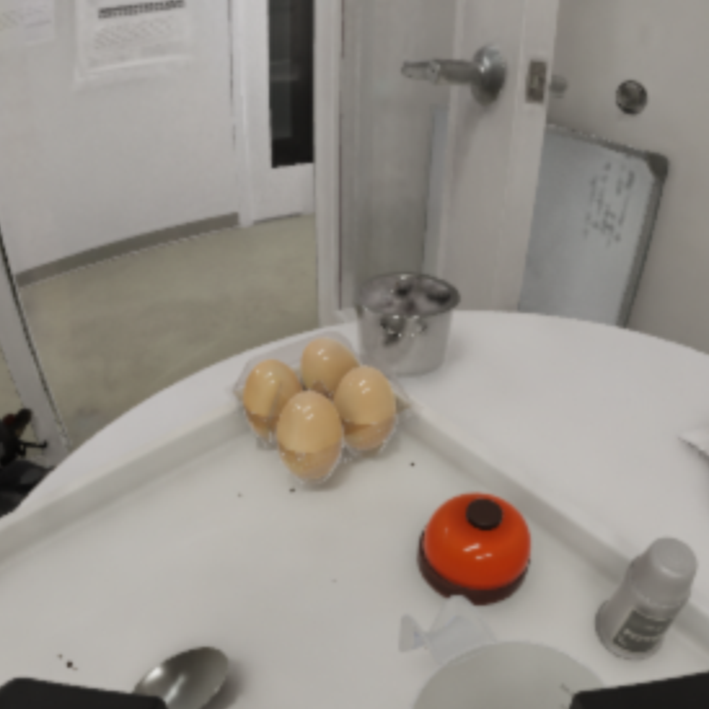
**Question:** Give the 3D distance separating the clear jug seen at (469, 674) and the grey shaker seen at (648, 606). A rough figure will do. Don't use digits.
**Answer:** eleven centimetres

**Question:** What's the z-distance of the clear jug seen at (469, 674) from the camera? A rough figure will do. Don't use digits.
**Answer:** nineteen centimetres

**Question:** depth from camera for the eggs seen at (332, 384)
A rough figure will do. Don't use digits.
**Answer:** thirty-six centimetres

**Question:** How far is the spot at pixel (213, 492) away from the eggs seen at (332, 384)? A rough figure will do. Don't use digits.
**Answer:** twelve centimetres

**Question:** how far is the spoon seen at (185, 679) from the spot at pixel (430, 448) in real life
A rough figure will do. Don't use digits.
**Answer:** twenty-four centimetres

